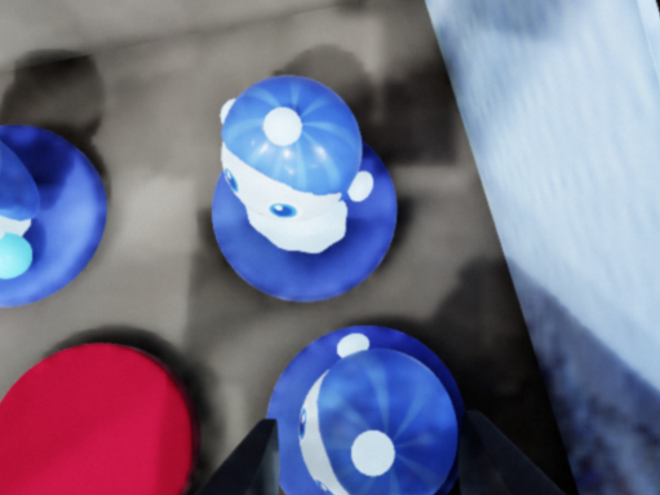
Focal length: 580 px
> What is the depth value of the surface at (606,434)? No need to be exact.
About 11 cm.
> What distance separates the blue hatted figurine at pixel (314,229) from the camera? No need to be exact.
About 13 cm.
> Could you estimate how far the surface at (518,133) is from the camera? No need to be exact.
About 12 cm.
